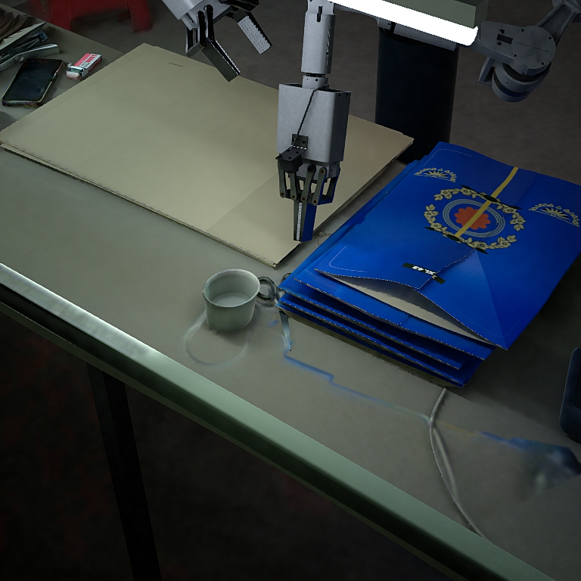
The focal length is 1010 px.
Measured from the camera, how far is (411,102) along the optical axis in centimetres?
193.3

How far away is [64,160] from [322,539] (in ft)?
2.953

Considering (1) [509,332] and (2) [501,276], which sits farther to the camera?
(2) [501,276]

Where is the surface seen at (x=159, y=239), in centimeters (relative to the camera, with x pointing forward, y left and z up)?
(155.2, 20.1, 7.8)

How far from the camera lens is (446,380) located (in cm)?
130.7

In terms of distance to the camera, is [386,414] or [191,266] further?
[191,266]

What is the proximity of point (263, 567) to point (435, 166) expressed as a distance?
88.2 centimetres

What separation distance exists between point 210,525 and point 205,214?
2.490 ft

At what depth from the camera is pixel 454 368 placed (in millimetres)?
1282

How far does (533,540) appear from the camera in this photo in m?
1.139

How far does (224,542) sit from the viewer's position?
2019 mm

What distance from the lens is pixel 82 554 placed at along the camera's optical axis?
2.005 m

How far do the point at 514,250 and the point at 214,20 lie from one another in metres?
0.521

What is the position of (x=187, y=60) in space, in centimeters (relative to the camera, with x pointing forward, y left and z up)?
(193.7, 19.6, 44.0)

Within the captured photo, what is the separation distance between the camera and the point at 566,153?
299.9 centimetres

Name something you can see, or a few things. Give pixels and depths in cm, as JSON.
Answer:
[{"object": "blue cover", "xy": [467, 278], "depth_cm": 134.6}, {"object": "beige sheet", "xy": [140, 50], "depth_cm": 197.3}, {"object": "small cup", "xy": [229, 305], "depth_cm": 142.1}, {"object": "black phone", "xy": [17, 94], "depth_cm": 185.1}]

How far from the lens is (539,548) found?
113.1 centimetres

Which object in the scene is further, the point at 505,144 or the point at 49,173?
the point at 505,144
